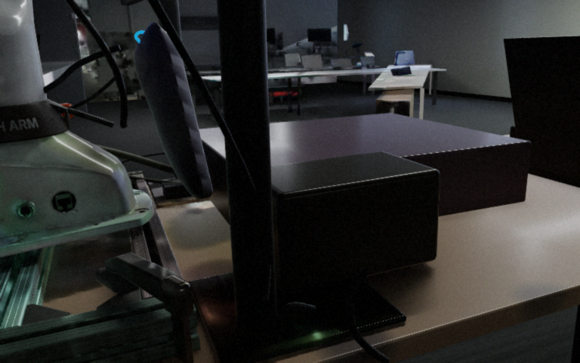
Query: which one is more distant pixel (169, 187) or pixel (390, 283)
Answer in a sentence.
Result: That's pixel (169, 187).
Query: Could you work out the distance between pixel (390, 283) and pixel (513, 232)? Answer in a sentence.
Result: That's roughly 8.3 in.
Query: In this picture, how far from the camera is pixel (387, 149)? Answer in a sentence.
Result: It's 25.7 in away.
Query: Which is farther away in this picture, pixel (513, 232) or pixel (398, 269)? Tell me briefly.
Result: pixel (513, 232)
Query: please estimate depth for pixel (477, 137)
Tell me briefly.
Result: 28.3 in or so.
Query: Along the viewing direction, how far away is pixel (528, 268)? Tell me briefly.
Result: Roughly 19.9 in.
